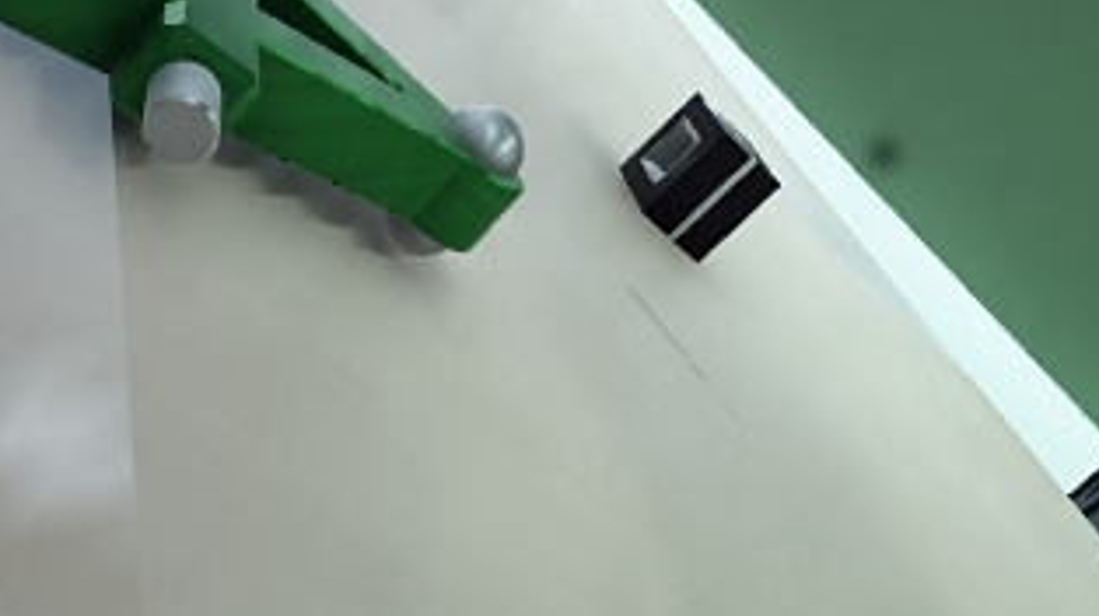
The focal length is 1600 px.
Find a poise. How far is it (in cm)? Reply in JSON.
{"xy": [687, 204], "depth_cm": 27.3}
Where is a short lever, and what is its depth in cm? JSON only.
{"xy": [295, 64], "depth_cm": 12.3}
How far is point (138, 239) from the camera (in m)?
0.105
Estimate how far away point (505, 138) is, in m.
0.141
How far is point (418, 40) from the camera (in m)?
0.233
